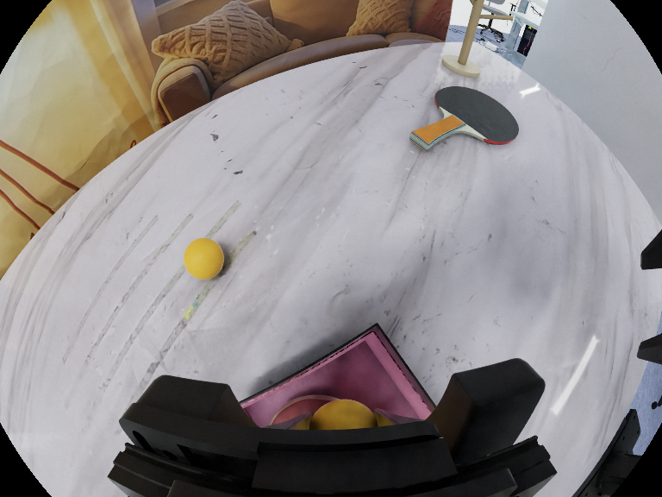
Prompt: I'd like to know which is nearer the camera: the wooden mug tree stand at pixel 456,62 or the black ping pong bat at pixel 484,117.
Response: the black ping pong bat

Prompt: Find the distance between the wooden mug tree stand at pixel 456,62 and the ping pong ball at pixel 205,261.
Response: about 591 millimetres

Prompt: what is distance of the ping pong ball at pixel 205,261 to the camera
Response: about 207 millimetres

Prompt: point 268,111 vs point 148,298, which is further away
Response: point 268,111

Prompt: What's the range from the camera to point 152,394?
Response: about 38 millimetres

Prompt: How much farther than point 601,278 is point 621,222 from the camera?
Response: about 36 millimetres

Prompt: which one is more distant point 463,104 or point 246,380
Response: point 463,104

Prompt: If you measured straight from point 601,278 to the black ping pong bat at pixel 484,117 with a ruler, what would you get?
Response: about 302 millimetres

